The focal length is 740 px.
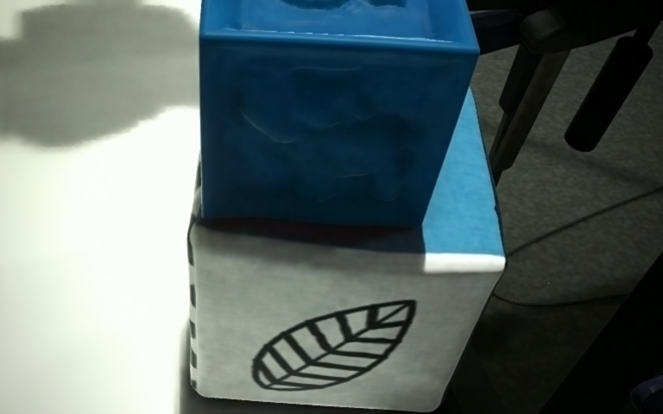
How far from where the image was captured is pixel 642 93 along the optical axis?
62.12 inches

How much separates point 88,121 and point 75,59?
42 mm

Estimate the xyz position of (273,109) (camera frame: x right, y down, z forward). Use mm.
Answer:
(-12, -20, 152)

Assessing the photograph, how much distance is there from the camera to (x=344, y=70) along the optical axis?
15.0 cm

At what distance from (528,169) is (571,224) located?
5.67 inches

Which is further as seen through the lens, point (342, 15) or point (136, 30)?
point (136, 30)

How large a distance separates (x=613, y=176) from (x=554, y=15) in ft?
3.499

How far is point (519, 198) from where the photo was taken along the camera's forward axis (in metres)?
1.336

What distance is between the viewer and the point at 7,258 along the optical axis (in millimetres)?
260

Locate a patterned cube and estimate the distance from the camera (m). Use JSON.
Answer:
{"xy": [360, 294], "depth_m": 0.182}

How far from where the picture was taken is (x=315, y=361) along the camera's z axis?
20.8cm

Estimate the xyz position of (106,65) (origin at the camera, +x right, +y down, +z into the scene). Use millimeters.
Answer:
(-101, -64, 333)

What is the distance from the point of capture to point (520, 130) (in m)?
0.492

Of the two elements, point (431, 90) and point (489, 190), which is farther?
point (489, 190)

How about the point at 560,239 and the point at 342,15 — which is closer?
the point at 342,15

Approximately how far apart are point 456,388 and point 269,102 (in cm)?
85.6

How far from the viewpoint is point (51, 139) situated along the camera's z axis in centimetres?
30.0

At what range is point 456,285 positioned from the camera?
182mm
